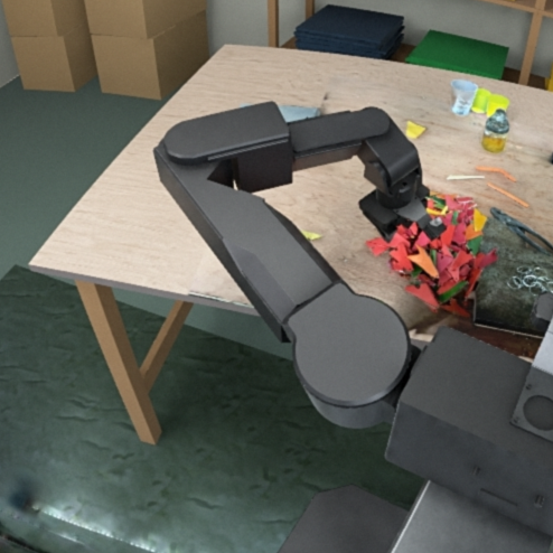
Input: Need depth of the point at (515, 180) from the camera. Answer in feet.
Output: Roughly 4.0 ft.
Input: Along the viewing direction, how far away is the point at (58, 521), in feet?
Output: Roughly 4.6 ft.
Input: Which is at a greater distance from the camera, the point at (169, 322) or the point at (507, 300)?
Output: The point at (169, 322).
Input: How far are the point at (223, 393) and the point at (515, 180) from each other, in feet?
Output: Roughly 3.4 ft.
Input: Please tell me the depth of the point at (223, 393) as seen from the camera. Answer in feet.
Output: Roughly 5.6 ft.
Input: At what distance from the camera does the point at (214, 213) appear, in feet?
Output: Roughly 2.3 ft.
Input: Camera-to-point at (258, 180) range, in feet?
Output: Roughly 2.6 ft.
